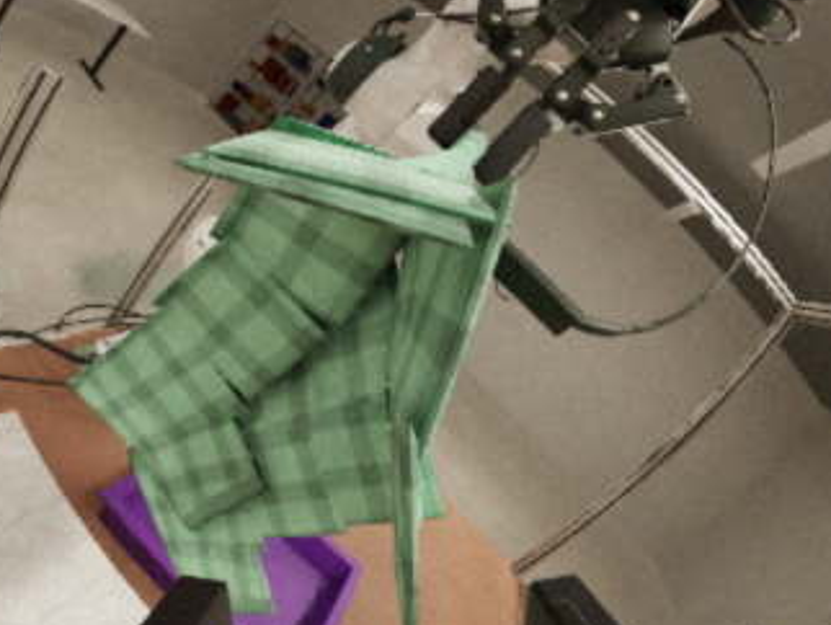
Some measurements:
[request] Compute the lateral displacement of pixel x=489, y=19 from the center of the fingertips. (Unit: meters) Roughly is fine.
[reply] The side offset from the fingertips to pixel x=489, y=19 works out to 0.05 m to the right.
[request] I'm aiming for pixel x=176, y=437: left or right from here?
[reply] Measured against the claw, pixel x=176, y=437 lies left.
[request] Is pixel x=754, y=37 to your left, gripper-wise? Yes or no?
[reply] no
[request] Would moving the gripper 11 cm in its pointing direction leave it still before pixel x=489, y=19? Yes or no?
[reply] no
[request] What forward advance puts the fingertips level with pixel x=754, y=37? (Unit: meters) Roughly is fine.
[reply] Measured along the approach axis, the fingertips are short of pixel x=754, y=37 by 0.03 m.
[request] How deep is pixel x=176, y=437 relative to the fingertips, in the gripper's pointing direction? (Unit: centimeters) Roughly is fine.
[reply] The fingertips would draw level with pixel x=176, y=437 after a forward move of 21 cm.
